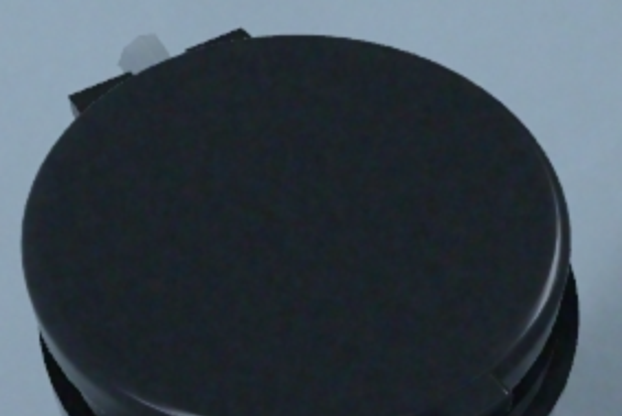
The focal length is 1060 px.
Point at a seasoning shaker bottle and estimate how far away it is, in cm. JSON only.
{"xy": [343, 252], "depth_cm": 6.7}
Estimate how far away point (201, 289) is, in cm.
6.5
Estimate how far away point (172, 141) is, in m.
0.07
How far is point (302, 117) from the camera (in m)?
0.08
